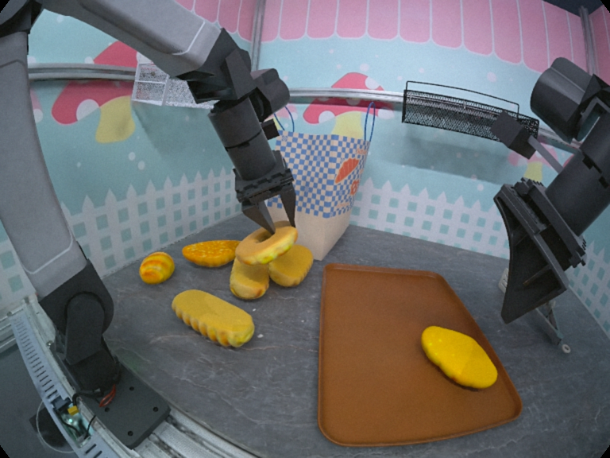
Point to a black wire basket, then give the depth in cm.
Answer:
[405,90], 51.3 cm

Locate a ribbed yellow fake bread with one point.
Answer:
[194, 302]

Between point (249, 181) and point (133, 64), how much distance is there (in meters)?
0.442

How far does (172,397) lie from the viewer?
216mm

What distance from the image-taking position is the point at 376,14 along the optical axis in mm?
616

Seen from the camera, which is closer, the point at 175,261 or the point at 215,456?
the point at 215,456

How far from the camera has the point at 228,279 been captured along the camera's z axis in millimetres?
460

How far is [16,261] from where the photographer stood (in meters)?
0.254

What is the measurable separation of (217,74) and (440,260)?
0.637m

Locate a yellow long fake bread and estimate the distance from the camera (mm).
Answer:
(460, 352), 260 mm

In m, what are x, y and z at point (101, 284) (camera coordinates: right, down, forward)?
(-0.178, 0.048, 0.172)

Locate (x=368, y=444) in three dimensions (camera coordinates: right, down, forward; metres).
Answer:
(0.060, 0.203, 0.178)

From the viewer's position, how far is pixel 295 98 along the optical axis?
0.803 metres

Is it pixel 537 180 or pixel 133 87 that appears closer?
pixel 133 87

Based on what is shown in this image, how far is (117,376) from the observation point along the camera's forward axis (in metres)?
0.195

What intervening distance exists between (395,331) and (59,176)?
662 millimetres

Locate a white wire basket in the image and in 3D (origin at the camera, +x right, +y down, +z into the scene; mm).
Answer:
(166, 89), at (-255, -257, 378)

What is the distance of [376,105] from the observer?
0.719 meters

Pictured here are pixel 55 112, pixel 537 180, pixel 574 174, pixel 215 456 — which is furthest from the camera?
pixel 537 180

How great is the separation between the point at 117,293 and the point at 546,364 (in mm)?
744

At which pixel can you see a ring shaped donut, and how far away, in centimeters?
[257,245], 36.5 centimeters

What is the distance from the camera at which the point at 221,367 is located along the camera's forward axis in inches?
10.72
